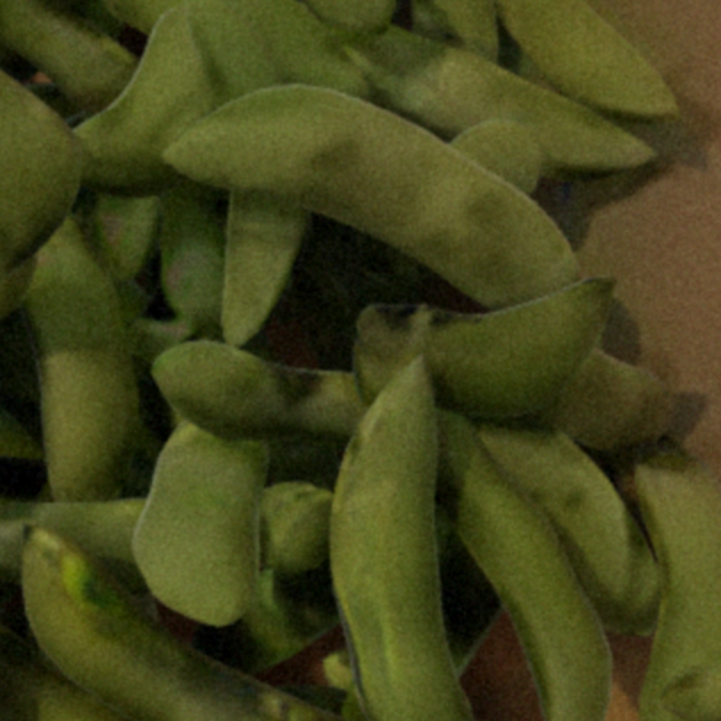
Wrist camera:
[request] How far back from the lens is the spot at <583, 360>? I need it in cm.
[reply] It's about 14.7 cm away.
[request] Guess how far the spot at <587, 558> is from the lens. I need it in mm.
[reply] Estimated at 158 mm.
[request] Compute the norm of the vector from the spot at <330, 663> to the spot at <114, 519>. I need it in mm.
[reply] They're about 38 mm apart.
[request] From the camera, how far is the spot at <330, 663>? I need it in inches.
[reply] 6.7 in or so.
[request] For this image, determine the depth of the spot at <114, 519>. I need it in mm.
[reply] Around 158 mm.
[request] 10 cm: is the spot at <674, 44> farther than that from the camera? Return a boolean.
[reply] True
